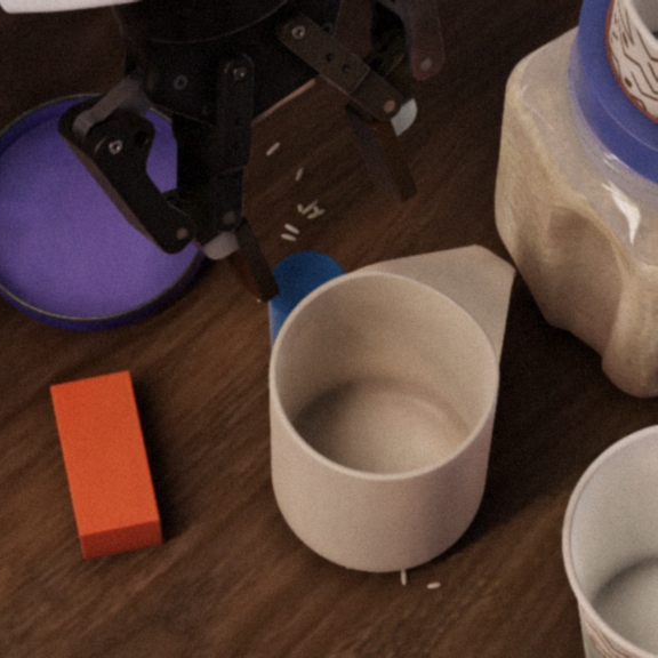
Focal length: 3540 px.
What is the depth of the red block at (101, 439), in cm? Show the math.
Physical size ≈ 6.5 cm
Opposite edges: (89, 378), (124, 551)
Size in the image = √((124 - 89)² + (551 - 378)²) = 177 px
Distance from the camera = focal length × physical size / size in the image = 3540 × 6.5 / 177 = 130.0 cm
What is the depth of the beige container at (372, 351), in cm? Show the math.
Physical size ≈ 7.8 cm
Opposite edges: (269, 386), (494, 419)
Size in the image = √((494 - 269)² + (419 - 386)²) = 227 px
Distance from the camera = focal length × physical size / size in the image = 3540 × 7.8 / 227 = 121.6 cm
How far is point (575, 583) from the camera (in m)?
1.181
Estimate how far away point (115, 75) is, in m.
1.385
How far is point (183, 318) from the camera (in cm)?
134.5
